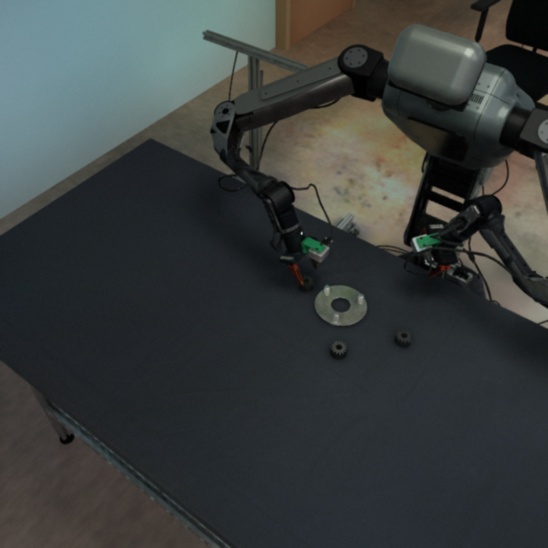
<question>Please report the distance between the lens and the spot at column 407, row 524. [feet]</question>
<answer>about 3.8 feet</answer>
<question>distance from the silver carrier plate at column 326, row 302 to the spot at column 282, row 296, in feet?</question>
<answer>about 0.4 feet</answer>
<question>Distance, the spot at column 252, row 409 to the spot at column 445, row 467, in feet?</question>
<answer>about 1.4 feet</answer>
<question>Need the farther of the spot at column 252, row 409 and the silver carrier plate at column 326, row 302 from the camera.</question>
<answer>the silver carrier plate at column 326, row 302</answer>
